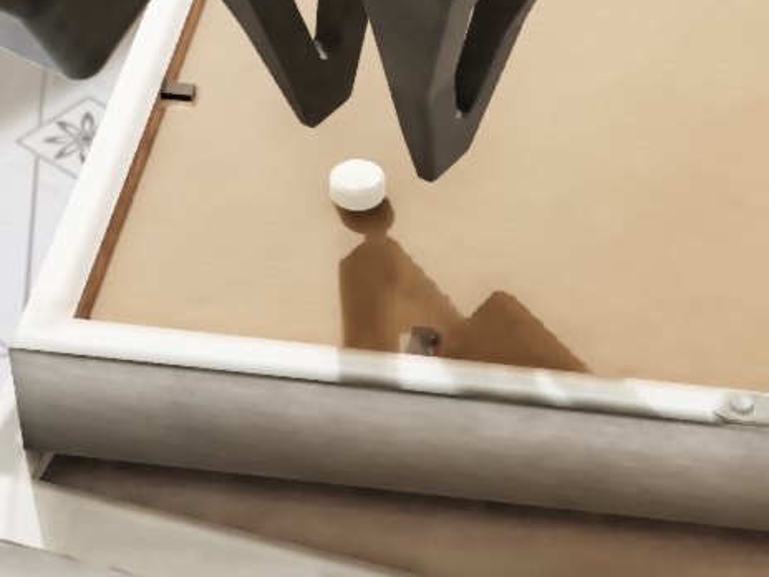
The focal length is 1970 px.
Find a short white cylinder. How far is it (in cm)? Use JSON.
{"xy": [350, 191], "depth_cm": 41.1}
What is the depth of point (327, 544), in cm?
38.5
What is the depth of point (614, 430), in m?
0.37
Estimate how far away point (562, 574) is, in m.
0.38
